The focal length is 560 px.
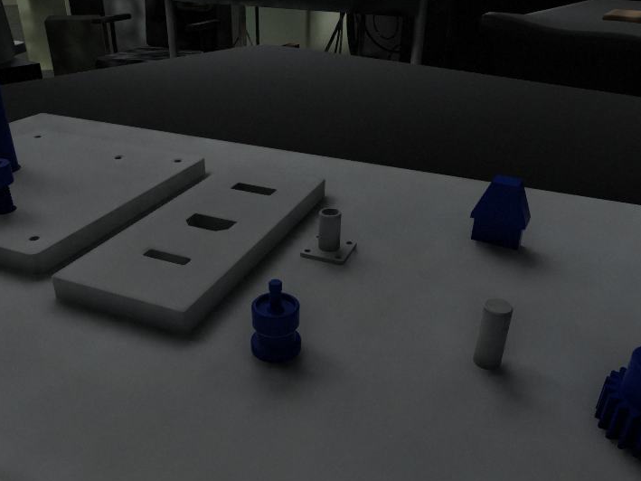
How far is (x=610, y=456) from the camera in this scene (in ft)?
0.43

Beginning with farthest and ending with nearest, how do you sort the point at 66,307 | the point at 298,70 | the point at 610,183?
the point at 298,70, the point at 610,183, the point at 66,307

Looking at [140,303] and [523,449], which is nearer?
[523,449]

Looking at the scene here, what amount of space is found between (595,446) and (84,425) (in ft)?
0.40

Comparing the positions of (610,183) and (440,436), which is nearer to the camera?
(440,436)

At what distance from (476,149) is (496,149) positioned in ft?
0.04

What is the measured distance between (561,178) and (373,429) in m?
0.22

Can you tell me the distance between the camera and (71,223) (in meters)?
0.21

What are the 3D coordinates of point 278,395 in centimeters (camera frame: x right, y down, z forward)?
(-1.1, 4.0, 14.4)

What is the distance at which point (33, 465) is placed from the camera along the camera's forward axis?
0.12m

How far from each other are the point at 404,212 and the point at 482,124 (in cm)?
18.5

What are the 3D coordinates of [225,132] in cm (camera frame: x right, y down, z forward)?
(-6.3, -7.1, 36.6)

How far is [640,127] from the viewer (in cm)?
40.3

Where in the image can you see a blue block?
(493,217)

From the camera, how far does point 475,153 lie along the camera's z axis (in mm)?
342

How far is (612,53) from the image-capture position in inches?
48.54

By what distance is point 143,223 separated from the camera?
21.2cm

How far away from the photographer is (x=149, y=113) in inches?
15.84
